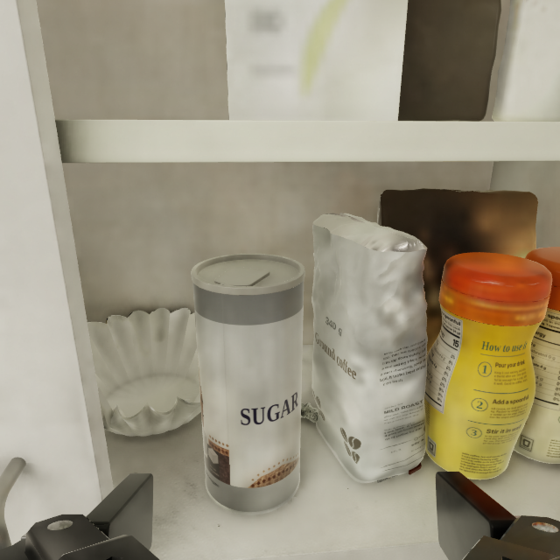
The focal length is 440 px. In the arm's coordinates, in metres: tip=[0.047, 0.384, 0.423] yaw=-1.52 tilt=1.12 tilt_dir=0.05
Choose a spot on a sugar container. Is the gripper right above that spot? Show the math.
Sugar container: at (261, 332)
Going straight down, the gripper lands: below the picture
Gap right in the picture ≈ -0.016 m
Gap up in the picture ≈ 0.136 m
Picture right, in the arm's axes = (cos(yaw), sin(yaw)) = (cos(-1.52), sin(-1.52)) = (0.051, -0.999)
Picture up, in the arm's axes = (-sin(yaw), cos(yaw)) = (0.999, 0.051)
Move = gap right × picture right + gap up × picture up = -0.016 × (0.051, -0.999) + 0.136 × (0.999, 0.051) = (0.135, 0.023) m
New position = tip + move = (0.047, 0.384) + (0.135, 0.023) = (0.182, 0.407) m
Distance to move = √(0.135² + 0.023²) = 0.137 m
Lined up (within 0.02 m)? 0.137 ≥ 0.02, so no
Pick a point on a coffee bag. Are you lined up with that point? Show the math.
Coffee bag: at (383, 439)
Going straight down, the gripper lands: below the picture
Gap right in the picture ≈ 0.078 m
Gap up in the picture ≈ 0.171 m
Picture right, in the arm's axes = (cos(yaw), sin(yaw)) = (cos(-1.52), sin(-1.52)) = (0.051, -0.999)
Picture up, in the arm's axes = (-sin(yaw), cos(yaw)) = (0.999, 0.051)
Move = gap right × picture right + gap up × picture up = 0.078 × (0.051, -0.999) + 0.171 × (0.999, 0.051) = (0.175, -0.069) m
New position = tip + move = (0.047, 0.384) + (0.175, -0.069) = (0.222, 0.315) m
Distance to move = √(0.175² + (-0.069)²) = 0.188 m
Lined up (within 0.02 m)? 0.188 ≥ 0.02, so no
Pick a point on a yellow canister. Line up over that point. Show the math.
Yellow canister: at (472, 387)
Going straight down, the gripper lands: below the picture
Gap right in the picture ≈ 0.138 m
Gap up in the picture ≈ 0.165 m
Picture right, in the arm's axes = (cos(yaw), sin(yaw)) = (cos(-1.52), sin(-1.52)) = (0.051, -0.999)
Picture up, in the arm's axes = (-sin(yaw), cos(yaw)) = (0.999, 0.051)
Move = gap right × picture right + gap up × picture up = 0.138 × (0.051, -0.999) + 0.165 × (0.999, 0.051) = (0.172, -0.129) m
New position = tip + move = (0.047, 0.384) + (0.172, -0.129) = (0.219, 0.255) m
Distance to move = √(0.172² + (-0.129)²) = 0.215 m
Lined up before the move (within 0.02 m)? 0.215 ≥ 0.02, so no
